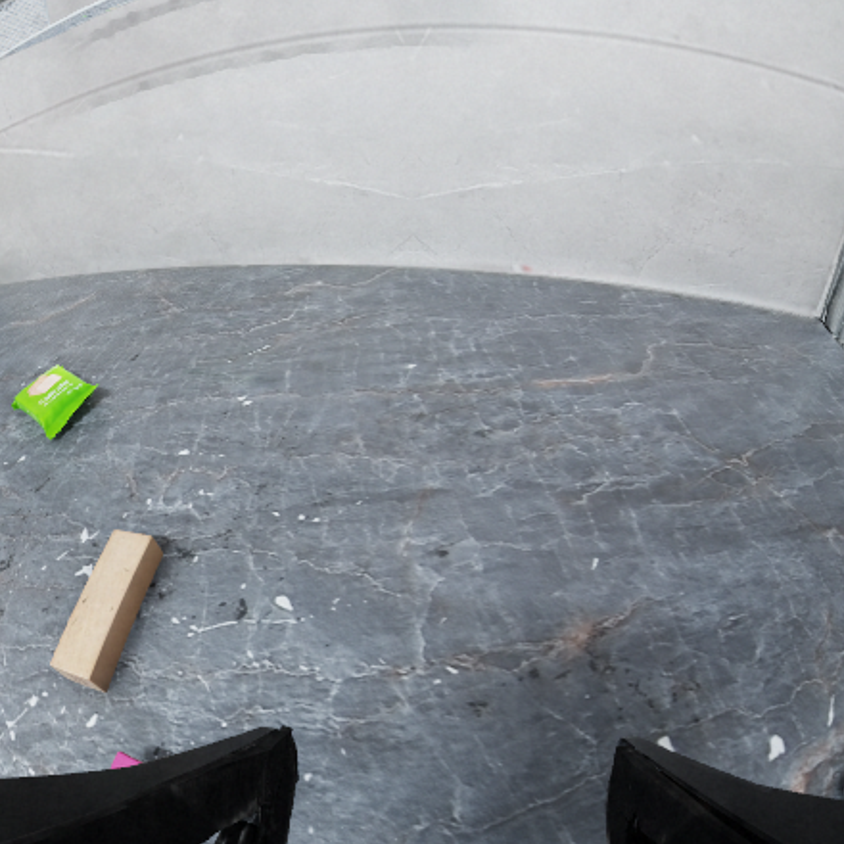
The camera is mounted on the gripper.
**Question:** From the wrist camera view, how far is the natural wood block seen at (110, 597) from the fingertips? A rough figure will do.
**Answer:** 18 centimetres.

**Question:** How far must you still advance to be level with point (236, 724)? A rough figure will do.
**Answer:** 8 centimetres.

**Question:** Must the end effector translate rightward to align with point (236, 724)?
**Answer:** No.

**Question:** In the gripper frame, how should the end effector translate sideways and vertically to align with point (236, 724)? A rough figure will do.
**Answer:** Left: 8 centimetres, down: 5 centimetres.

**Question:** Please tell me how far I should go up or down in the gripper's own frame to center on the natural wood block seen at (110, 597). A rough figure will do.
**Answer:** Down: 2 centimetres.

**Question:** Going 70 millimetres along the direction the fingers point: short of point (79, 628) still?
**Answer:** Yes.

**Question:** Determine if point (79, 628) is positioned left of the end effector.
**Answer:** Yes.

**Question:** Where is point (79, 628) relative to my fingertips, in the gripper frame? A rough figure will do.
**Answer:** Left: 16 centimetres, down: 3 centimetres, forward: 9 centimetres.

